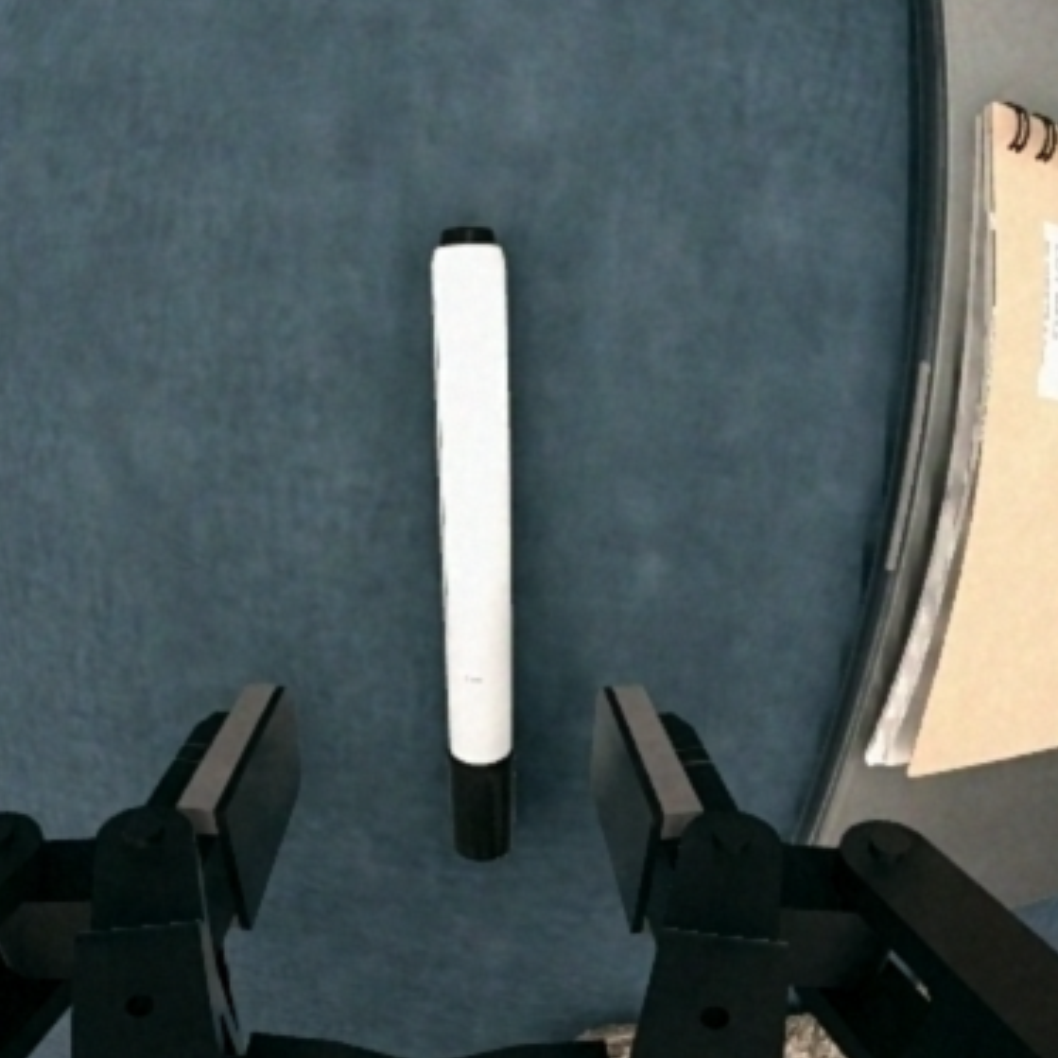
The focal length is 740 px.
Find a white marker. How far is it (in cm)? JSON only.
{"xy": [489, 537], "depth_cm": 14.6}
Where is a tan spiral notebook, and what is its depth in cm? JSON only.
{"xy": [1039, 625], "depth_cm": 13.1}
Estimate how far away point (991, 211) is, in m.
0.118
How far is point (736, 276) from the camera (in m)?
0.146
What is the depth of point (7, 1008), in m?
0.060
